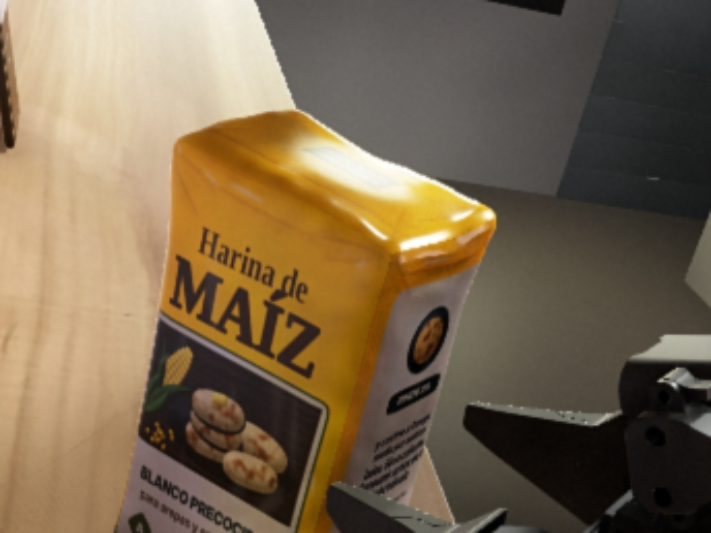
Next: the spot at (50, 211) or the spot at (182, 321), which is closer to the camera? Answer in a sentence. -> The closer one is the spot at (182, 321).
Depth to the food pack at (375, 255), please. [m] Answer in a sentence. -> The depth is 0.387 meters.
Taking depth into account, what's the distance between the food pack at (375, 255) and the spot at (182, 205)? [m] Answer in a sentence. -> It comes to 0.084 meters.
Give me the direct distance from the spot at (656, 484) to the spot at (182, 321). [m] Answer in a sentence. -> It's about 0.191 meters.
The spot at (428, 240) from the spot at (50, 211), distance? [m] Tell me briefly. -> Just about 0.455 meters.
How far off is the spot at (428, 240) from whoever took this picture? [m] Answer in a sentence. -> I'd estimate 0.406 meters.
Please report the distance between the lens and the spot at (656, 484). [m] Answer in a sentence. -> The depth is 0.334 meters.
